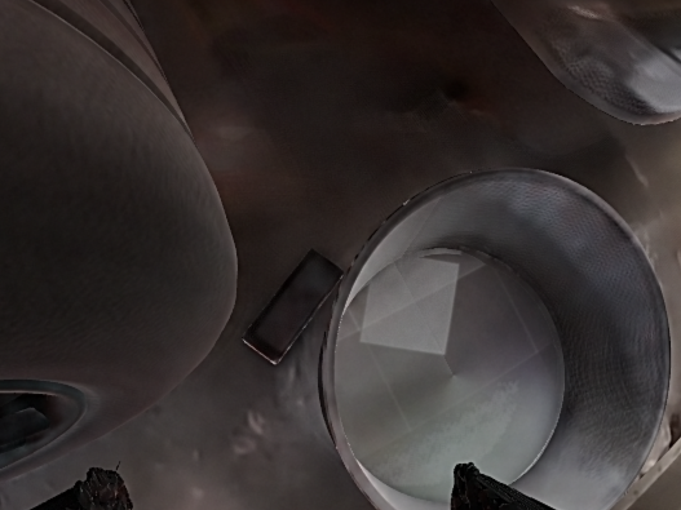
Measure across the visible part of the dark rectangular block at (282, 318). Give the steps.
Actual span ≈ 15.1 cm
Edges: (258, 352), (328, 259)
Span in the image = √((328 − 258)² + (352 − 259)²) = 116 px
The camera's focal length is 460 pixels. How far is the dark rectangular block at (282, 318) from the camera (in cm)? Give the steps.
Distance from the camera = focal length × actual span / span in the image = 460 × 15.1 / 116 = 59.9 cm
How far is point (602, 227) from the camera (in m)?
0.33
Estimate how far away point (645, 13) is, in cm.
27.9
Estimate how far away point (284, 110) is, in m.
0.68
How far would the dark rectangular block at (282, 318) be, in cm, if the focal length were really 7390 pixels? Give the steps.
Distance from the camera = focal length × actual span / span in the image = 7390 × 15.1 / 116 = 962.0 cm
